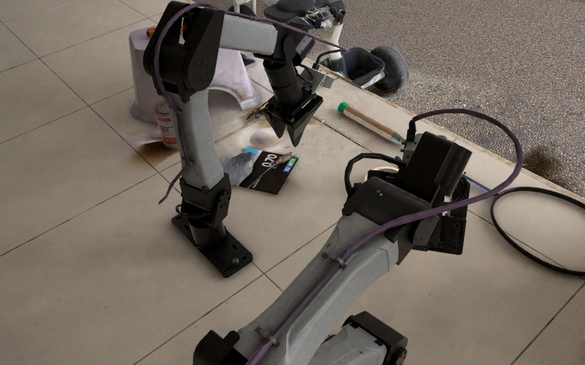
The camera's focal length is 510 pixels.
(1) If I'm looking through this camera, how far away is the spot at pixel column 245, row 157 in inches? Use a full sentence.
Solution: The scene depth at the spot at pixel column 245, row 157 is 46.4in.
(2) If I'm looking through this camera, how far away is the spot at pixel column 40, row 111 in inches? Use a full sentence.
Solution: The scene depth at the spot at pixel column 40, row 111 is 56.3in.
(3) If I'm looking through this camera, how far away is the spot at pixel column 107, row 133 in inches? Use a full sentence.
Solution: The scene depth at the spot at pixel column 107, row 133 is 52.2in.
(4) If I'm looking through this camera, how far away is the black string packet seen at column 271, row 178 in inches? Use a full sentence.
Solution: The scene depth at the black string packet seen at column 271, row 178 is 45.0in.
(5) If I'm looking through this camera, how far away is the spot at pixel column 469, row 353 in inches? Use a full sentence.
Solution: The scene depth at the spot at pixel column 469, row 353 is 31.8in.
(6) If I'm looking through this camera, how far away is the spot at pixel column 57, row 341 in inches? Use a full sentence.
Solution: The scene depth at the spot at pixel column 57, row 341 is 34.5in.
(7) Roughly how far is the spot at pixel column 245, row 157 from the black string packet seen at column 271, row 178 in the actual scene in inches? Use a full sentence.
Solution: Between the spot at pixel column 245, row 157 and the black string packet seen at column 271, row 178, the distance is 3.3in.
(8) Estimate the true distance between the spot at pixel column 40, row 111 and the spot at pixel column 107, row 133. Answer in inches. Use a full sentence.
Solution: The 3D distance between the spot at pixel column 40, row 111 and the spot at pixel column 107, row 133 comes to 10.1in.
